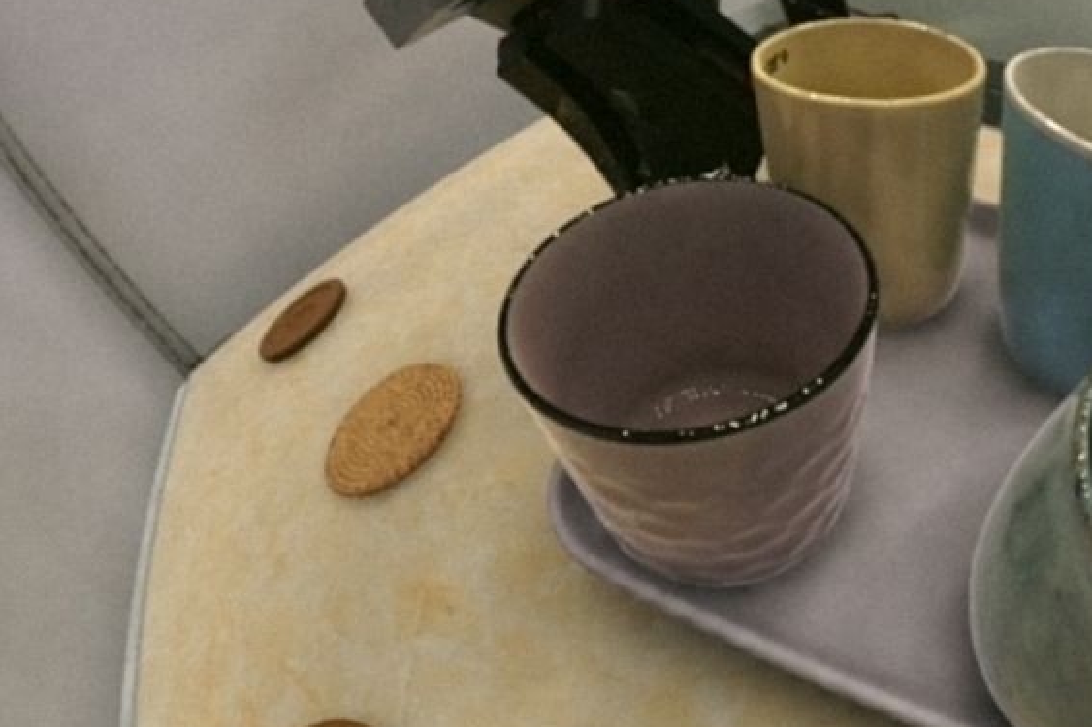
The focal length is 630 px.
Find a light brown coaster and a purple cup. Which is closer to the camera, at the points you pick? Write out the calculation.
Light brown coaster: pixel (396, 435), depth ≈ 36.6 cm
Purple cup: pixel (738, 388), depth ≈ 22.1 cm
Depths: 22.1 < 36.6
Closer: purple cup
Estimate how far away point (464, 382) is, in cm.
38.4
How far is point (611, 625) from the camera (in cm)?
23.9
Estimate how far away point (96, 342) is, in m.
0.53
